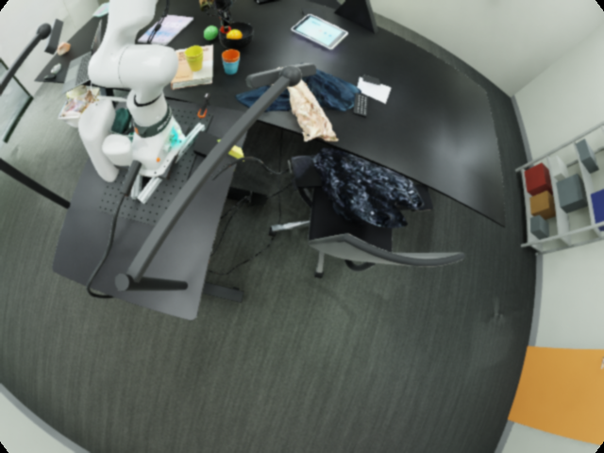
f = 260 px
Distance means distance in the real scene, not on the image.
(1) What's the spatial distance between pixel (324, 12) and pixel (240, 17)?
Solution: 56cm
(2) Check if the black stand at pixel (361, 8) is closer to camera than the laptop at pixel (74, 77). (Y/N)
Solution: N
(3) which one is more distant pixel (141, 177) or the chair at pixel (323, 236)
Solution: the chair at pixel (323, 236)
(4) Estimate depth: the white tablet at pixel (320, 28).
Solution: 111cm
(5) distance camera pixel (350, 133)
Solution: 103cm
(6) What is the depth value of pixel (240, 17)?
Solution: 111cm
(7) Which one is less deep in the scene, the dark crumpled sheet at pixel (359, 192) or pixel (203, 364)?
Solution: the dark crumpled sheet at pixel (359, 192)
(8) farther from camera: the beige cloth at pixel (307, 108) than pixel (327, 229)? (Y/N)
Solution: N
